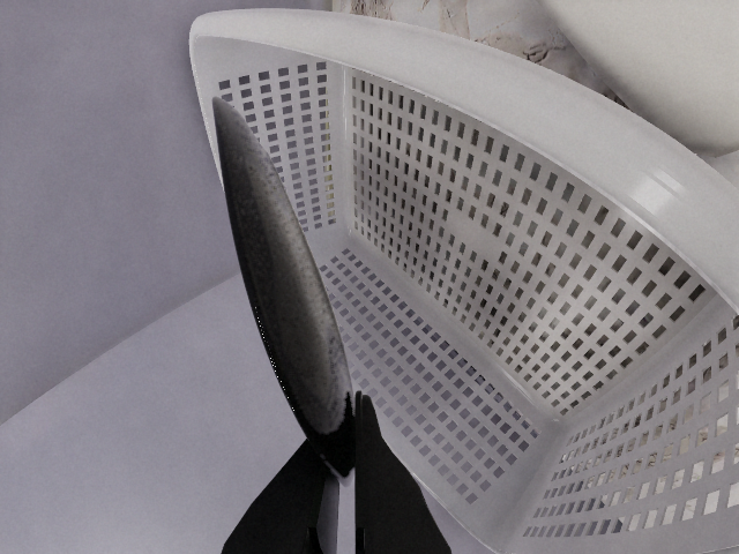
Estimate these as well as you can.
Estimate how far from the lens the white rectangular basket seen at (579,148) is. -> 4.3 cm
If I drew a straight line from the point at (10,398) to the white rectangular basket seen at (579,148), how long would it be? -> 53.8 cm
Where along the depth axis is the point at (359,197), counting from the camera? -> 30.9 cm
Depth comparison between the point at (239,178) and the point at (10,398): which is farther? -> the point at (10,398)
